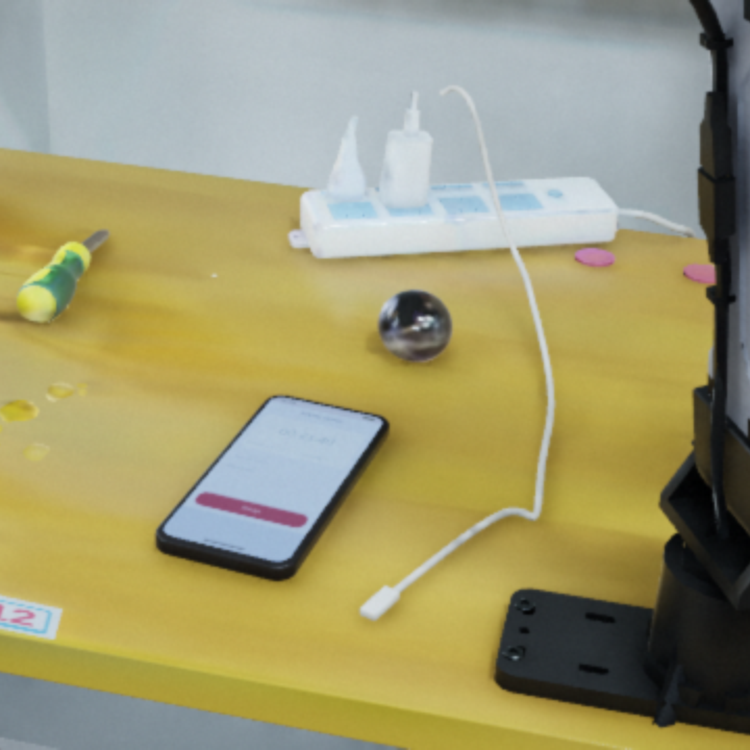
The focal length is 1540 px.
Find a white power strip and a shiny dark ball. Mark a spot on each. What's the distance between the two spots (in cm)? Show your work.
White power strip: at (405, 234), depth ~ 113.7 cm
Shiny dark ball: at (421, 330), depth ~ 97.9 cm
Difference in the image plane ~ 7.5 cm
Depth difference = 113.7 - 97.9 = 15.8 cm
Distance = sqrt(difference in the image plane**2 + depth difference**2) = sqrt(7.5**2 + 15.8**2) = 17.5 cm
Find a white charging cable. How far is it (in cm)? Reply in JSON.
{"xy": [376, 603], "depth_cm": 76.4}
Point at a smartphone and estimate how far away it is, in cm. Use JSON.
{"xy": [228, 519], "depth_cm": 81.5}
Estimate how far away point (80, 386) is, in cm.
95.4
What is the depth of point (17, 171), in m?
1.260
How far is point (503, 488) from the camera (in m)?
0.873
